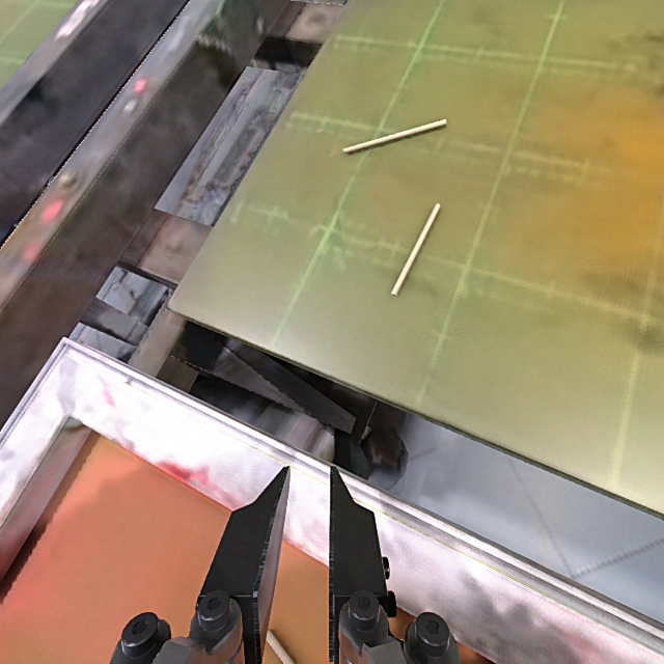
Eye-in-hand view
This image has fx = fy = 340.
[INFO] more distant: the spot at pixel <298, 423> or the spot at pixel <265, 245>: the spot at pixel <298, 423>
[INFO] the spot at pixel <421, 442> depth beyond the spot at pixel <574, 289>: 838 mm
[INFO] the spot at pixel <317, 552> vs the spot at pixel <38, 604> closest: the spot at pixel <317, 552>
